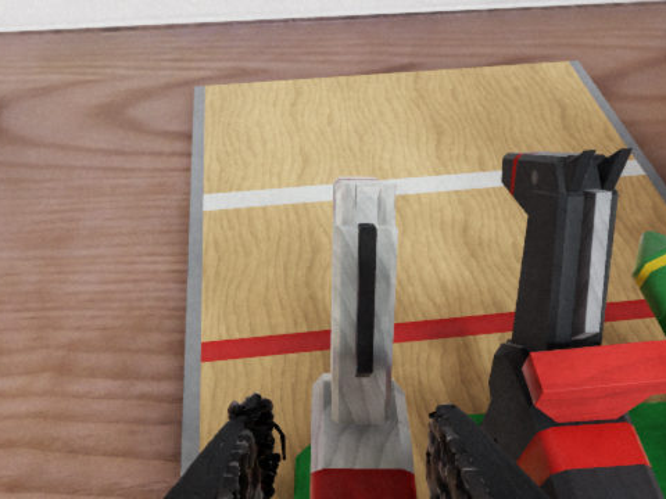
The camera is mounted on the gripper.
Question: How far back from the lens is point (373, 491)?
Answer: 0.131 metres

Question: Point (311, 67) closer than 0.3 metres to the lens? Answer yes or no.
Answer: no

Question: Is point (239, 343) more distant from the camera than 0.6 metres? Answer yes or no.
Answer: no

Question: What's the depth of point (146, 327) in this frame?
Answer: 0.266 metres

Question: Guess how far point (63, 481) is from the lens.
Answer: 0.221 metres

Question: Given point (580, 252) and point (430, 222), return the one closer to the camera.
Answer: point (580, 252)

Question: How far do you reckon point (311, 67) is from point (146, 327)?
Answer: 0.220 metres

